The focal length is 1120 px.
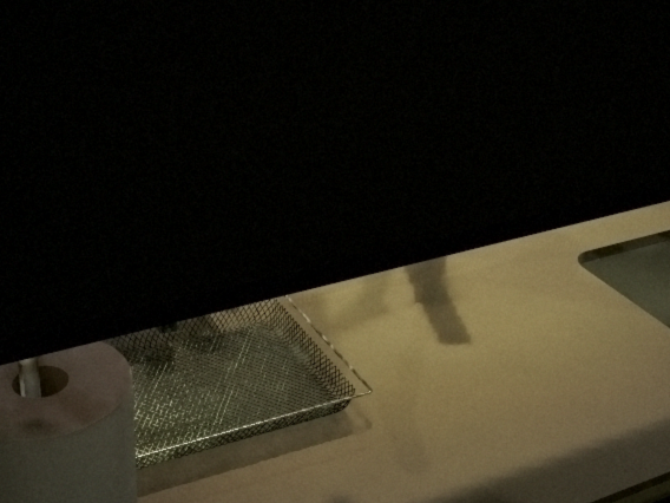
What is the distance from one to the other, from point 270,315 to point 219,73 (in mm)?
849

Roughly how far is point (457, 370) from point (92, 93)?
89.0cm

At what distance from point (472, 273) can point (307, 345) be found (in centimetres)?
30.8

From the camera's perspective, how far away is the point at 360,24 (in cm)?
63.3

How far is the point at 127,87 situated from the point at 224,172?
0.08m

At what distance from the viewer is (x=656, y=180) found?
82.6 cm

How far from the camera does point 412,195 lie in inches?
28.01

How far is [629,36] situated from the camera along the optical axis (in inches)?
29.30

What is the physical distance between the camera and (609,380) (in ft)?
4.55

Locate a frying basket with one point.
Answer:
(352,396)

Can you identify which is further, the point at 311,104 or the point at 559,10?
the point at 559,10

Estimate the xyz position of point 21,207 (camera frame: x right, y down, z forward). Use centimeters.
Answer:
(-16.2, -2.3, 57.9)

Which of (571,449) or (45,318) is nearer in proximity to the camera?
(45,318)

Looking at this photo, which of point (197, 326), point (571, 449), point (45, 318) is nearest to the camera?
point (45, 318)

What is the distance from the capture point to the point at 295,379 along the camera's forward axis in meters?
1.35

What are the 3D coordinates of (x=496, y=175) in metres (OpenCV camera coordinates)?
(0.106, -0.050, 0.741)

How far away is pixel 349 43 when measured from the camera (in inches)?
24.99

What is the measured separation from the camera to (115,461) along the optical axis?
2.658ft
